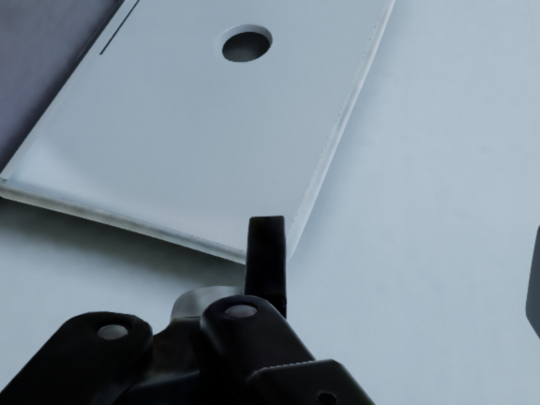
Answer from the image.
Query: How far off is the point at 528,37 from whoever took this picture? In cm, please. A rough figure will do.
Result: 32 cm
Query: Work out which of the point at 483,378 and the point at 518,0 is closer to the camera.
Result: The point at 483,378
Query: Say how far the point at 483,378 is from the point at 277,279. In cm, please. A rough figure will do.
Result: 12 cm
Query: Give me the direct distance from the point at 528,37 to the point at 477,265. In cm, please. A rough figure will do.
Result: 11 cm
Query: Tell me if the point at 477,265 is beyond 10 cm from the camera. Write 1 for yes and 0 for no.
Result: 1
Query: Nearer to camera: the point at 457,261, or the point at 277,279?
Result: The point at 277,279
Query: please estimate depth for the point at 332,52
In cm, please. A rough figure will do.
Result: 29 cm
Query: What is the Euclidean distance between the point at 457,261 and the point at 332,52? In cm, please. A rough figure will do.
Result: 9 cm
